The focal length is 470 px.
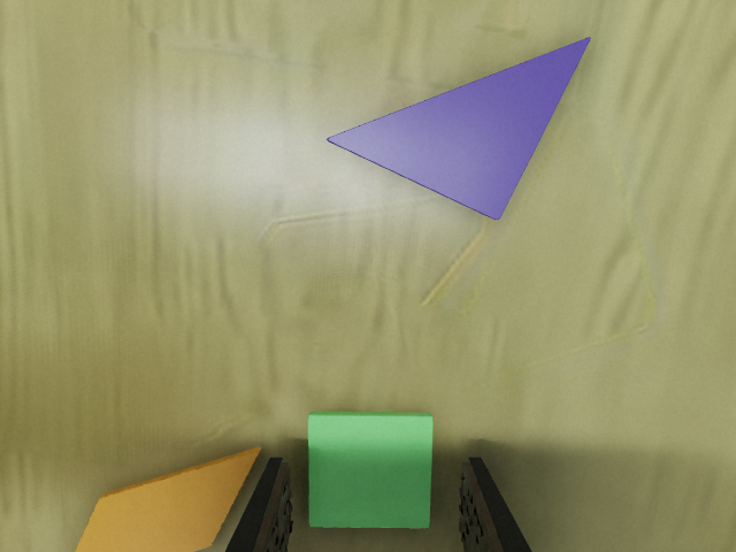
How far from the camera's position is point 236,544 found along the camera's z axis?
0.110 metres

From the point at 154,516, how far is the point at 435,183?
14.8 cm

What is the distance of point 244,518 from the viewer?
0.390ft

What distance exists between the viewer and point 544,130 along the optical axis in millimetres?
141

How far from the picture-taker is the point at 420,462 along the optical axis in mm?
160

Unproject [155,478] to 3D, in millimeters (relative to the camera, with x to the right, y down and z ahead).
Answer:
(-74, 70, 163)

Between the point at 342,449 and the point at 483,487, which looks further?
the point at 342,449

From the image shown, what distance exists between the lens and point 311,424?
15.7 centimetres

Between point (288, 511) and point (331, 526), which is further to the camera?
point (331, 526)

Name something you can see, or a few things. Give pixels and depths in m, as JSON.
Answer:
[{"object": "green square", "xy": [363, 447], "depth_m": 0.159}, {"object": "purple medium triangle", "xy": [483, 137], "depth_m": 0.141}, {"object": "orange parallelogram", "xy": [153, 523], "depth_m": 0.164}]

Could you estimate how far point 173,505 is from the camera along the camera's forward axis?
0.162m

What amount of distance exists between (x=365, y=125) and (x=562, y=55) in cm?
6.1

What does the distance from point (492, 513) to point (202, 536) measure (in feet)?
0.343

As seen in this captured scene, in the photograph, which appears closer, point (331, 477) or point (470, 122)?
point (470, 122)

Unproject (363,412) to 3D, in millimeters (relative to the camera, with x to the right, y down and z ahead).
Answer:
(-1, 46, 159)

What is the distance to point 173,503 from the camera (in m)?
0.162

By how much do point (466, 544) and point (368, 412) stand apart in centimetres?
4.8

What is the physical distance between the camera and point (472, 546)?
0.130 m
